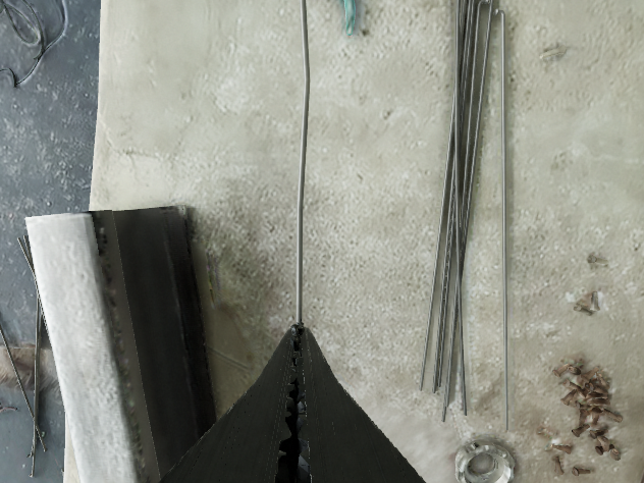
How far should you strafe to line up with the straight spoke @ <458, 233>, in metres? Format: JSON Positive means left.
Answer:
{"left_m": -0.099}
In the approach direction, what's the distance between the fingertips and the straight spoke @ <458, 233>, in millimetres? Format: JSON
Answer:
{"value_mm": 83}
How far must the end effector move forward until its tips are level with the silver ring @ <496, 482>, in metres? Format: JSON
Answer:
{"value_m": 0.043}
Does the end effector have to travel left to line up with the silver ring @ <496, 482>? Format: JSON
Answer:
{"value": false}
